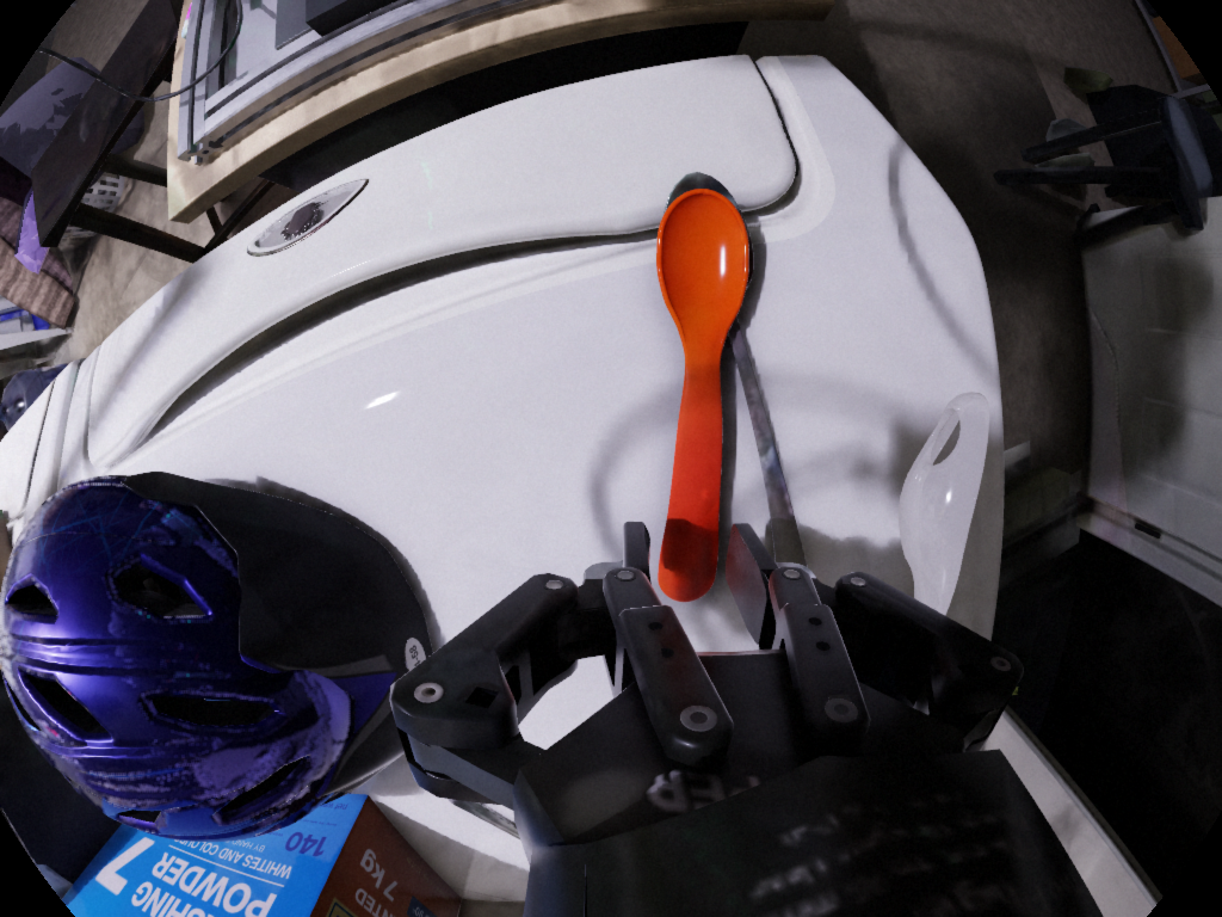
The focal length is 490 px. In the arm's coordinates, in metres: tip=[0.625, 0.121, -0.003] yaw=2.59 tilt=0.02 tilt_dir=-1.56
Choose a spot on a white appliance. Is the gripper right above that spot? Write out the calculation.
White appliance: pixel (390, 205)
Where the gripper would land: (679, 531)
Gap right in the image ≈ -0.145 m
Gap up in the image ≈ 0.143 m
Image right, in the arm's axes = (cos(yaw), sin(yaw)) = (cos(2.59), sin(2.59)) = (-0.852, 0.524)
Image up, in the arm's axes = (-sin(yaw), cos(yaw)) = (-0.524, -0.852)
Move = gap right · image right + gap up · image up = -0.145 · (-0.852, 0.524) + 0.143 · (-0.524, -0.852) = (0.049, -0.198) m
Goal = tip + move = (0.625, 0.121) + (0.049, -0.198) = (0.674, -0.077) m
Length of the move = √(0.049² + (-0.198)²) = 0.204 m
Lined up (within 0.02 m)? 0.204 ≥ 0.02, so no
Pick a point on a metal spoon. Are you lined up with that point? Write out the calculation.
Metal spoon: pixel (781, 504)
Where the gripper would land: (679, 531)
Gap right in the image ≈ 0.043 m
Gap up in the image ≈ 0.010 m
Image right, in the arm's axes = (cos(yaw), sin(yaw)) = (cos(2.59), sin(2.59)) = (-0.852, 0.524)
Image up, in the arm's axes = (-sin(yaw), cos(yaw)) = (-0.524, -0.852)
Move = gap right · image right + gap up · image up = 0.043 · (-0.852, 0.524) + 0.010 · (-0.524, -0.852) = (-0.042, 0.014) m
Goal = tip + move = (0.625, 0.121) + (-0.042, 0.014) = (0.583, 0.135) m
Length of the move = √((-0.042)² + 0.014²) = 0.044 m
Lined up (within 0.02 m)? 0.044 ≥ 0.02, so no
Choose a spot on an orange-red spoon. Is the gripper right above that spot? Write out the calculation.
Orange-red spoon: pixel (697, 217)
Where the gripper would land: (679, 531)
Gap right in the image ≈ 0.001 m
Gap up in the image ≈ 0.122 m
Image right, in the arm's axes = (cos(yaw), sin(yaw)) = (cos(2.59), sin(2.59)) = (-0.852, 0.524)
Image up, in the arm's axes = (-sin(yaw), cos(yaw)) = (-0.524, -0.852)
Move = gap right · image right + gap up · image up = 0.001 · (-0.852, 0.524) + 0.122 · (-0.524, -0.852) = (-0.065, -0.103) m
Goal = tip + move = (0.625, 0.121) + (-0.065, -0.103) = (0.560, 0.018) m
Length of the move = √((-0.065)² + (-0.103)²) = 0.122 m
Lined up (within 0.02 m)? 0.122 ≥ 0.02, so no
